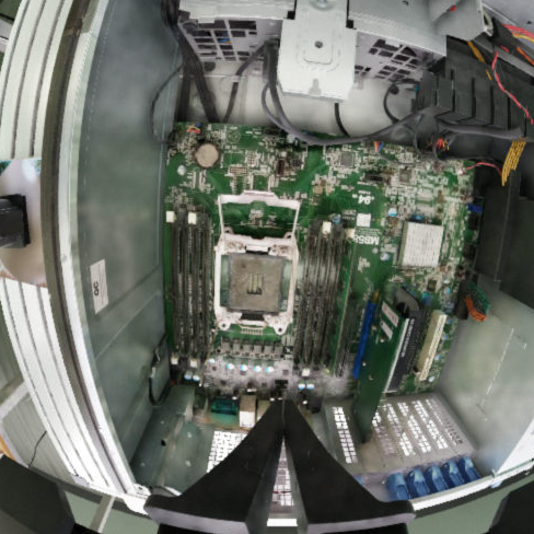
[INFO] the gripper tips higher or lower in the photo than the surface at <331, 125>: lower
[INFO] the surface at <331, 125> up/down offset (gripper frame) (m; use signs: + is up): 0.134
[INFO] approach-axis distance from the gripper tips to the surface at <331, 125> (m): 0.188
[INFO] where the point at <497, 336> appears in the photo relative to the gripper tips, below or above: above
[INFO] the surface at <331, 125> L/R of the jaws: right
